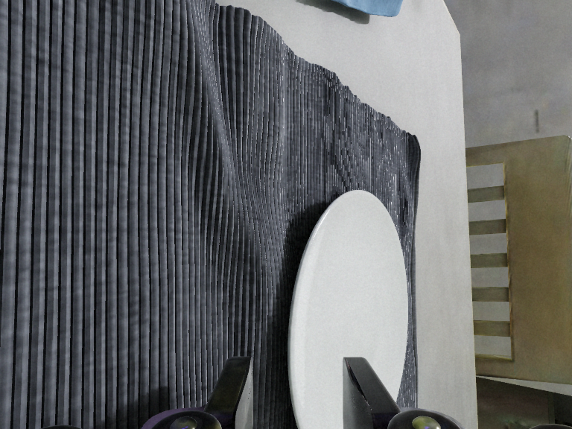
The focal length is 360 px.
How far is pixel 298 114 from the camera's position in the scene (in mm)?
169

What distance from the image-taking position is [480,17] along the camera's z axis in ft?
4.238

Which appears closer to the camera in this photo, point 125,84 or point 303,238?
point 125,84

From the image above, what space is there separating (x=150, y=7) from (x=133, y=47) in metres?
0.012

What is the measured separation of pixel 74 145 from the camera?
86mm

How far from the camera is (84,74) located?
3.50 inches

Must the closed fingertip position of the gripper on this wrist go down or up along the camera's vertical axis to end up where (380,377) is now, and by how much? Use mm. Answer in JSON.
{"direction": "down", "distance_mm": 47}

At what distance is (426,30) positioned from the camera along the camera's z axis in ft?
1.284

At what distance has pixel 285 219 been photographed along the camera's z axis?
0.509 feet

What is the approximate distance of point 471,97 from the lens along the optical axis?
4.304ft

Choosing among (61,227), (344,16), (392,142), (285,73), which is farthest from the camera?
(392,142)

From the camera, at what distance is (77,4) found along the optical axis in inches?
3.47

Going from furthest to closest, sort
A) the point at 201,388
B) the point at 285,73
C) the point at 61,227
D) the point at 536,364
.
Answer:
the point at 536,364, the point at 285,73, the point at 201,388, the point at 61,227

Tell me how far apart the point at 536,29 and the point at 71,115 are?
1542mm

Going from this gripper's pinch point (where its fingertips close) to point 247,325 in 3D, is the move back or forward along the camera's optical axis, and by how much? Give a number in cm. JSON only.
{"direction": "forward", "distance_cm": 2.7}

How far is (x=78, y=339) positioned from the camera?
0.276ft

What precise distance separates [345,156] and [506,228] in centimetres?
55.9

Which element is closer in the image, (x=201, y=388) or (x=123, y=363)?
(x=123, y=363)

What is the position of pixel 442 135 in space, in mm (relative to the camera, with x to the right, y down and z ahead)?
(190, -96, 436)

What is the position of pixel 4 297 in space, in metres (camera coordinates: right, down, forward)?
(-0.057, 0.017, 0.073)

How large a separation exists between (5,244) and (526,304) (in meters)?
0.747

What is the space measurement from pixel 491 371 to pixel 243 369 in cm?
71.1

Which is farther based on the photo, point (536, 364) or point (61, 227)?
point (536, 364)

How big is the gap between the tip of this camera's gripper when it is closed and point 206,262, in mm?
48

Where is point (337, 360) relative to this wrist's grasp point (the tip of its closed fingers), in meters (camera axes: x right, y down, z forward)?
(0.022, 0.021, 0.071)

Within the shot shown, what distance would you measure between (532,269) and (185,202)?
2.274 ft

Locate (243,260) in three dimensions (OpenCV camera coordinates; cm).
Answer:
(-1.5, 1.6, 12.8)
